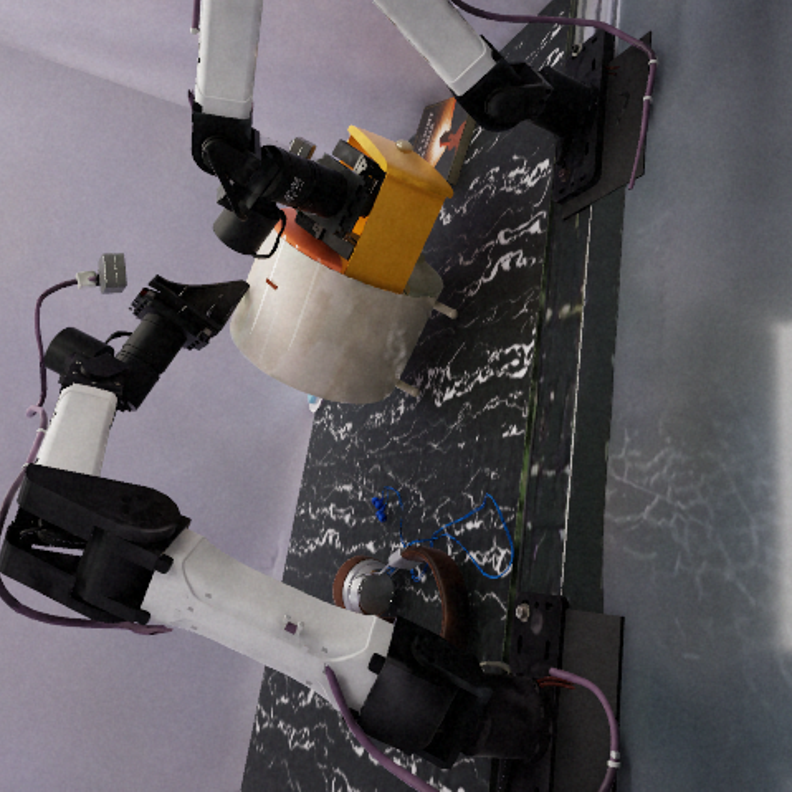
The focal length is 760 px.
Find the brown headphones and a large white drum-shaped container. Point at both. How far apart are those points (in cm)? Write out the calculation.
Brown headphones: at (354, 577), depth ≈ 90.3 cm
Large white drum-shaped container: at (303, 318), depth ≈ 91.5 cm
Difference across the image ≈ 31.4 cm
Depth difference = 91.5 - 90.3 = 1.2 cm
Straight-line distance = √(difference across the image² + depth difference²) = √(31.4² + 1.2²) = 31.4 cm
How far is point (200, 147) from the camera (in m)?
0.760
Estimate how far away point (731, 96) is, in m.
0.655
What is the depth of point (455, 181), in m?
1.130
